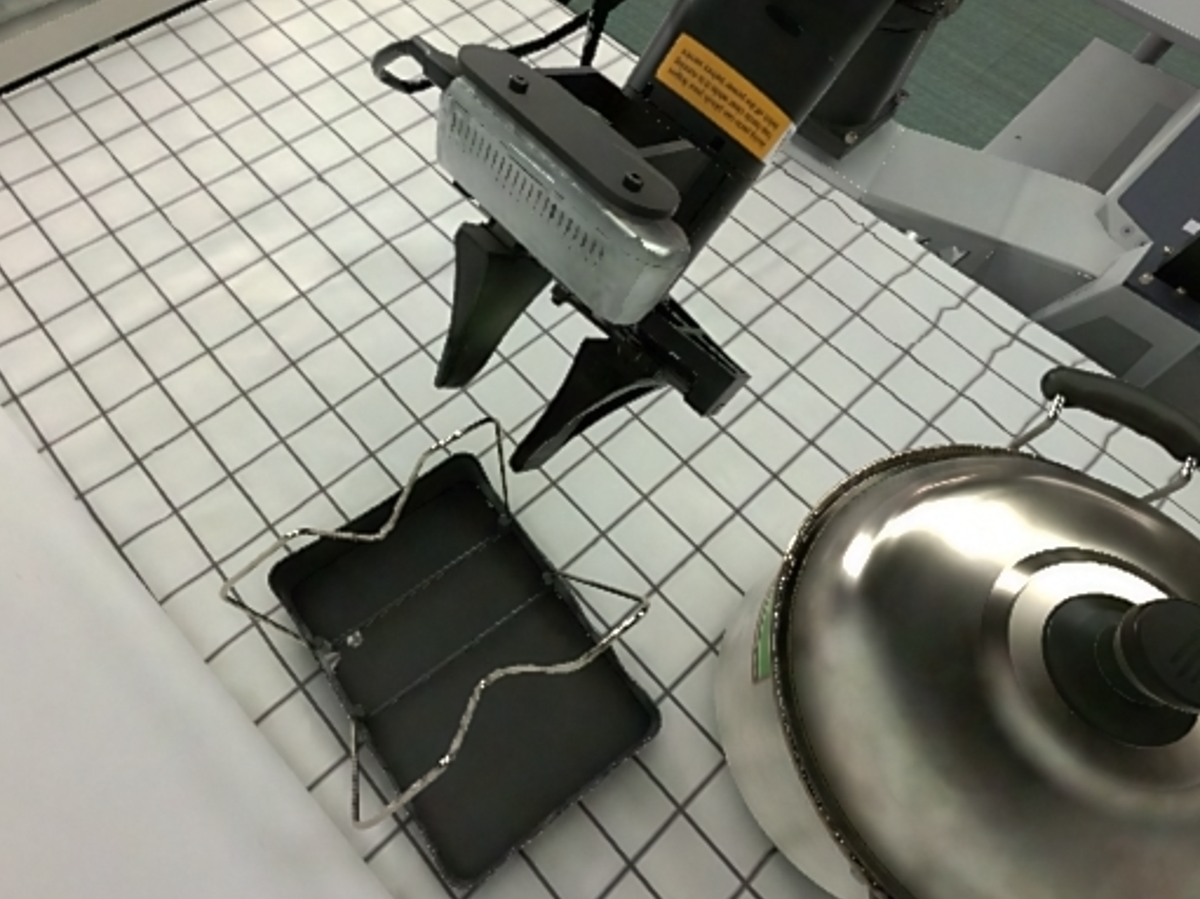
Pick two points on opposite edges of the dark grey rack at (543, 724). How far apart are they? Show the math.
Actual size: about 20.4 cm
Edge pixels: (343, 524), (574, 802)
Apparent size = sqrt((574 - 343)^2 + (802 - 524)^2) = 361 px
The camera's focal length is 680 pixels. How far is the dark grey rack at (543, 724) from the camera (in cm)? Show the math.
Depth = focal length * actual size / apparent size = 680 * 20.4 / 361 = 38.4 cm
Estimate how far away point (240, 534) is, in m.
0.426
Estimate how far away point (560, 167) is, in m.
0.171
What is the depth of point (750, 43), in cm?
19.9
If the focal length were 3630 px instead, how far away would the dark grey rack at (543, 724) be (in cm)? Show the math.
Depth = focal length * actual size / apparent size = 3630 * 20.4 / 361 = 205.1 cm
